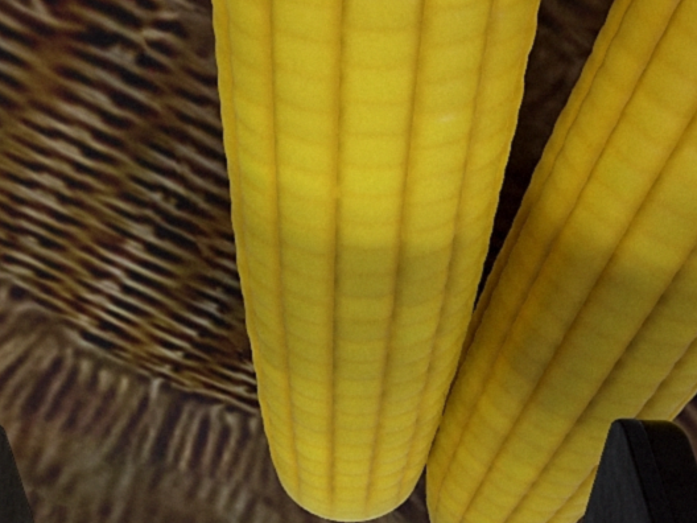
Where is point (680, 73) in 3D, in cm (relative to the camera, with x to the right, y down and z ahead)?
(4.9, -2.8, 14.9)

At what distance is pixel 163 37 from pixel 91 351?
0.299 feet

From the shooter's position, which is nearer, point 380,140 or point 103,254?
point 380,140

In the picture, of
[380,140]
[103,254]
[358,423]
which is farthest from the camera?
[103,254]

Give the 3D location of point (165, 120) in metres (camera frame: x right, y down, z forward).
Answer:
(-0.038, -0.029, 0.203)

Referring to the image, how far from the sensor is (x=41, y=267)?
0.753ft

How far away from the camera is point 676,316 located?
171 millimetres

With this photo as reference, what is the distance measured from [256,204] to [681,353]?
8.0 centimetres

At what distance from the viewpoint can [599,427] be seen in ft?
0.63

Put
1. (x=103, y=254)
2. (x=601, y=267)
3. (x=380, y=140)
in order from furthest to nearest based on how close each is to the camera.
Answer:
1. (x=103, y=254)
2. (x=601, y=267)
3. (x=380, y=140)

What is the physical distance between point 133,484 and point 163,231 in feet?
0.25

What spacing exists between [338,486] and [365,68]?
0.11 m

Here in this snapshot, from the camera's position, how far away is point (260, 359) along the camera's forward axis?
19.9cm

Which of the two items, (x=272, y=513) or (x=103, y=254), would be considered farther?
(x=272, y=513)

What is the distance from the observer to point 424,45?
0.14m

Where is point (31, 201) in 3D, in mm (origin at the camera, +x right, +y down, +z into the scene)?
(-70, -13, 217)

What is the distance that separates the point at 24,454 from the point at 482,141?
0.15 meters

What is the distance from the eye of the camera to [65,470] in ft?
0.82

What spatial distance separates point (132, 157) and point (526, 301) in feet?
0.29

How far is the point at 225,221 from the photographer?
22.1 cm

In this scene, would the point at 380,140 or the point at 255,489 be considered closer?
the point at 380,140

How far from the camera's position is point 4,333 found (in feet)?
0.77

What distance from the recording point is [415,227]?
0.16 meters
